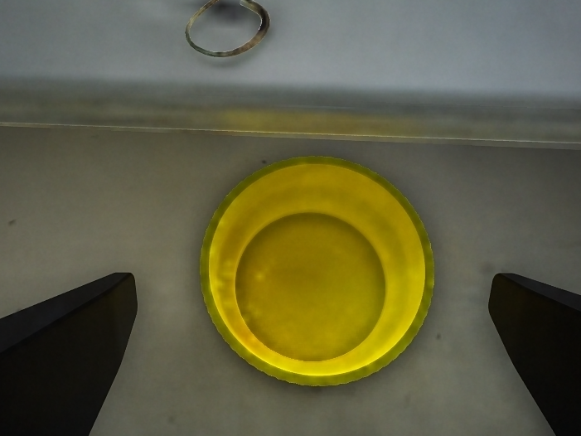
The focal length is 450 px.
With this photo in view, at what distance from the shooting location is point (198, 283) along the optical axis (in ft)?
0.474

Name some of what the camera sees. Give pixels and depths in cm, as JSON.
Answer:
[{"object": "yellow cup", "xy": [313, 288], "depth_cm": 14.1}]

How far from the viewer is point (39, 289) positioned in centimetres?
14.3

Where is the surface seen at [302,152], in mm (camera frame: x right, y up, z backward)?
(4, 23, -160)

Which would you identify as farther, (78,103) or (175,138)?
(175,138)

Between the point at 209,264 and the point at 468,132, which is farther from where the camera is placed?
the point at 209,264

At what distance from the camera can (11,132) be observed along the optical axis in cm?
16.1

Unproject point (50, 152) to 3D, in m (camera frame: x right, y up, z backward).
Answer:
(-0.084, 0.023, -0.159)

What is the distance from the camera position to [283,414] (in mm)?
132

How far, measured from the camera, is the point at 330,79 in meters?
0.085

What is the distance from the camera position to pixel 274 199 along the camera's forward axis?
0.442 ft

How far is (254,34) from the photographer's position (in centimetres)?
8.8

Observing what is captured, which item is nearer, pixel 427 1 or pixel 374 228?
pixel 427 1

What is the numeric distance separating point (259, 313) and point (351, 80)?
0.079 metres

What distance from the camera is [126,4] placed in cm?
9.0

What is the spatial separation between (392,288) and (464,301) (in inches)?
1.17

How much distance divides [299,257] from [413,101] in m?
0.072

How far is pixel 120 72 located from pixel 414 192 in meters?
0.105
